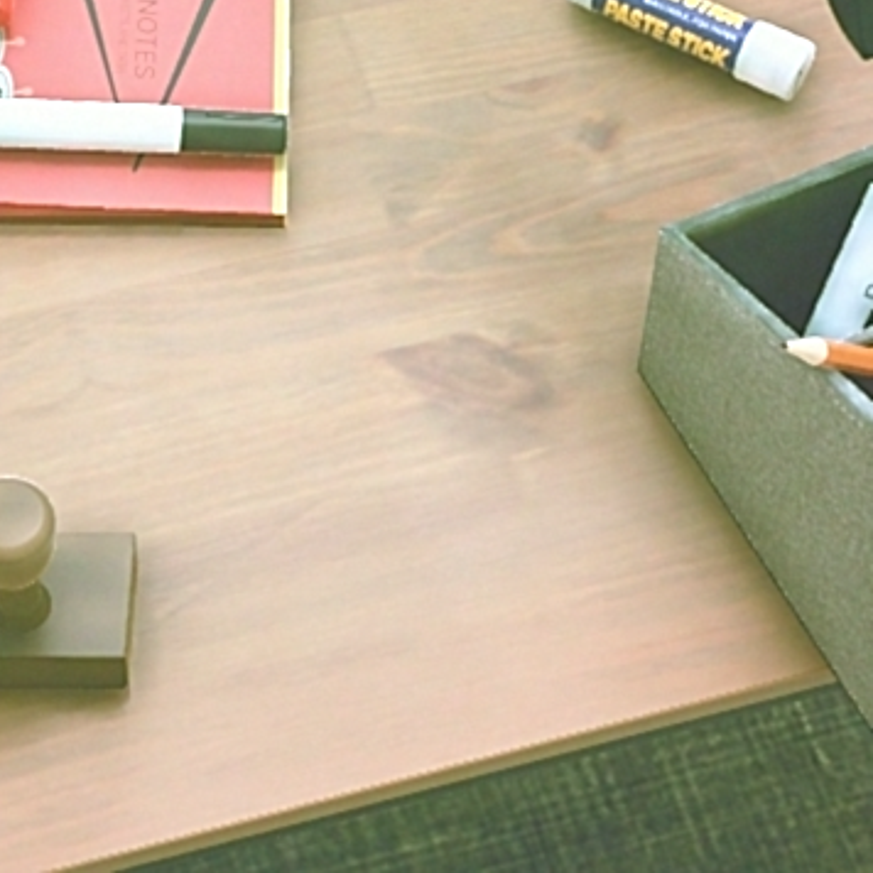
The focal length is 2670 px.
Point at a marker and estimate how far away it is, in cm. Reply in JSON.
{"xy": [160, 123], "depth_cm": 85.8}
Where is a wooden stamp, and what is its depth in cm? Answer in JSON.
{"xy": [13, 611], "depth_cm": 75.4}
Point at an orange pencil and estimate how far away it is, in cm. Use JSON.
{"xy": [815, 354], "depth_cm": 69.7}
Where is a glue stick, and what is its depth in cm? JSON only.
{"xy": [678, 20], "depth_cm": 89.3}
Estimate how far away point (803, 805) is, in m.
1.55
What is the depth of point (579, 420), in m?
0.82
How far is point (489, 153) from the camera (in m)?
0.88
